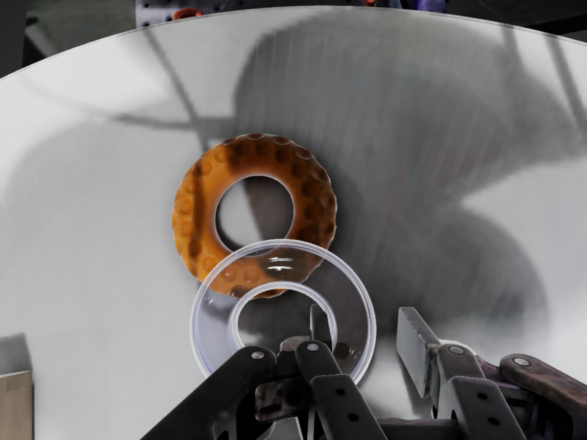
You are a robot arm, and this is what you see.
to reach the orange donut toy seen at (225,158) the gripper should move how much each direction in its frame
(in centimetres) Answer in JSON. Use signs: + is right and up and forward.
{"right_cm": -6.8, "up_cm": 7.6, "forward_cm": 3.0}

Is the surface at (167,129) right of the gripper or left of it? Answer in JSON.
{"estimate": "left"}

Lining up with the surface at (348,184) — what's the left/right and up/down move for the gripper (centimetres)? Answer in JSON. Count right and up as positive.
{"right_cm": -0.2, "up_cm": 6.2}

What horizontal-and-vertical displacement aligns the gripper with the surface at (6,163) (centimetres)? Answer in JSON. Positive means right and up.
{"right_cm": -22.4, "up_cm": 7.3}

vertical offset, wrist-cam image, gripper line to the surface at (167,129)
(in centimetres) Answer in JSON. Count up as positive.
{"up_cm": 9.4}

